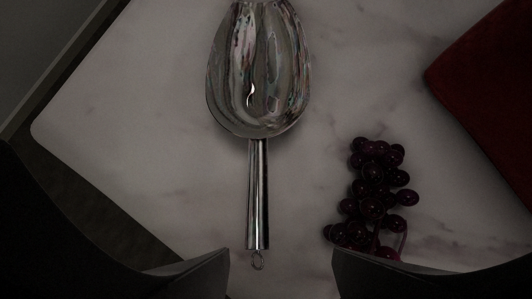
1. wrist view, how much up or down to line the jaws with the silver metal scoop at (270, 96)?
Up 0.026 m
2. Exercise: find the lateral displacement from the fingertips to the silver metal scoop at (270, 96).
Left 0.002 m
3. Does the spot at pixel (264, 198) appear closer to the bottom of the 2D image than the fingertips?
No
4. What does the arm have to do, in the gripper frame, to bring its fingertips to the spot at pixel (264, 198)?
Left 0.008 m, down 0.031 m and forward 0.084 m
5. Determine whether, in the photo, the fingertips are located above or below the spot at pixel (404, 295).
Above
